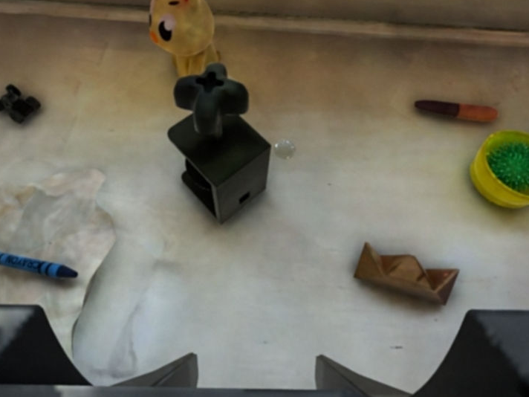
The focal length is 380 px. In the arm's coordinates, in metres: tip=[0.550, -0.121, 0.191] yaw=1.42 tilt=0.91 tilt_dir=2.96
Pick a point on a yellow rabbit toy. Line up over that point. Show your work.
Yellow rabbit toy: pixel (172, 18)
Spot straight below the gripper: (250, 368)
Error right in the picture ≈ -0.061 m
Error up in the picture ≈ 0.221 m
Picture right, in the arm's axes = (cos(yaw), sin(yaw)) = (cos(1.42), sin(1.42)) = (0.150, 0.989)
Picture up, in the arm's axes = (-sin(yaw), cos(yaw)) = (-0.989, 0.150)
Move = error right × picture right + error up × picture up = -0.061 × (0.150, 0.989) + 0.221 × (-0.989, 0.150) = (-0.228, -0.027) m
New position = tip + move = (0.550, -0.121) + (-0.228, -0.027) = (0.322, -0.148) m
Length of the move = √((-0.228)² + (-0.027)²) = 0.230 m
Lined up before the move (within 0.02 m)? 0.230 ≥ 0.02, so no
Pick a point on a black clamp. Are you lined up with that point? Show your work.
Black clamp: pixel (238, 175)
Spot straight below the gripper: (250, 368)
Error right in the picture ≈ -0.010 m
Error up in the picture ≈ 0.106 m
Picture right, in the arm's axes = (cos(yaw), sin(yaw)) = (cos(1.42), sin(1.42)) = (0.150, 0.989)
Picture up, in the arm's axes = (-sin(yaw), cos(yaw)) = (-0.989, 0.150)
Move = error right × picture right + error up × picture up = -0.010 × (0.150, 0.989) + 0.106 × (-0.989, 0.150) = (-0.106, 0.006) m
New position = tip + move = (0.550, -0.121) + (-0.106, 0.006) = (0.444, -0.115) m
Length of the move = √((-0.106)² + 0.006²) = 0.106 m
Lined up (within 0.02 m)? 0.106 ≥ 0.02, so no
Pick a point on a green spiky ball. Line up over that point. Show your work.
Green spiky ball: pixel (516, 166)
Spot straight below the gripper: (250, 368)
Error right in the picture ≈ 0.200 m
Error up in the picture ≈ 0.135 m
Picture right, in the arm's axes = (cos(yaw), sin(yaw)) = (cos(1.42), sin(1.42)) = (0.150, 0.989)
Picture up, in the arm's axes = (-sin(yaw), cos(yaw)) = (-0.989, 0.150)
Move = error right × picture right + error up × picture up = 0.200 × (0.150, 0.989) + 0.135 × (-0.989, 0.150) = (-0.104, 0.218) m
New position = tip + move = (0.550, -0.121) + (-0.104, 0.218) = (0.446, 0.097) m
Length of the move = √((-0.104)² + 0.218²) = 0.242 m
Lined up before the move (within 0.02 m)? 0.242 ≥ 0.02, so no
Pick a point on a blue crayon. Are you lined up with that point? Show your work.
Blue crayon: pixel (34, 268)
Spot straight below the gripper: (250, 368)
Error right in the picture ≈ -0.133 m
Error up in the picture ≈ 0.051 m
Picture right, in the arm's axes = (cos(yaw), sin(yaw)) = (cos(1.42), sin(1.42)) = (0.150, 0.989)
Picture up, in the arm's axes = (-sin(yaw), cos(yaw)) = (-0.989, 0.150)
Move = error right × picture right + error up × picture up = -0.133 × (0.150, 0.989) + 0.051 × (-0.989, 0.150) = (-0.070, -0.124) m
New position = tip + move = (0.550, -0.121) + (-0.070, -0.124) = (0.480, -0.245) m
Length of the move = √((-0.070)² + (-0.124)²) = 0.142 m
Lined up (within 0.02 m)? 0.142 ≥ 0.02, so no
